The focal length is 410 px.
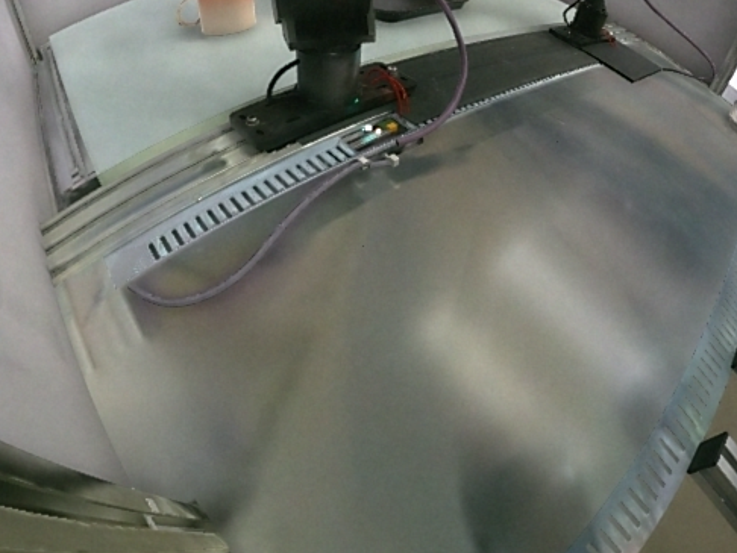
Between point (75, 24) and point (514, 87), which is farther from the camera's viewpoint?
point (75, 24)

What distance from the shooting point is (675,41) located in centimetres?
69.7

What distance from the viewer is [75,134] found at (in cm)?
41.5

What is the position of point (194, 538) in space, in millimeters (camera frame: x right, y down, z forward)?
(-77, 115, 145)

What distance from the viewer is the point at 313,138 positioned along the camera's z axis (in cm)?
37.4

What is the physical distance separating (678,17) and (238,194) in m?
1.066

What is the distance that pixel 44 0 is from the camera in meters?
0.571

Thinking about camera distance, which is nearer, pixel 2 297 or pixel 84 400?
pixel 2 297

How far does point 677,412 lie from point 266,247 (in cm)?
33.3

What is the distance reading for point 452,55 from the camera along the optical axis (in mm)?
511

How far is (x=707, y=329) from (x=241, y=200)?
426mm

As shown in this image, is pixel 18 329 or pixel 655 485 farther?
pixel 655 485

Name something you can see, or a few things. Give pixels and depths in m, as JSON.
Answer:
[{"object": "cable", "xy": [340, 176], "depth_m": 0.338}]

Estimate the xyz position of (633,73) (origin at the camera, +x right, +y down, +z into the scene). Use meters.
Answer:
(0.473, -0.370, 0.574)

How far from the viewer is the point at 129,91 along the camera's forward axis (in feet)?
1.427

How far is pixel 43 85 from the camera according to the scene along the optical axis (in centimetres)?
56.4

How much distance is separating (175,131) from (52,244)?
171 millimetres

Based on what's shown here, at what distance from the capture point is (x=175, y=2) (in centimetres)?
66.4
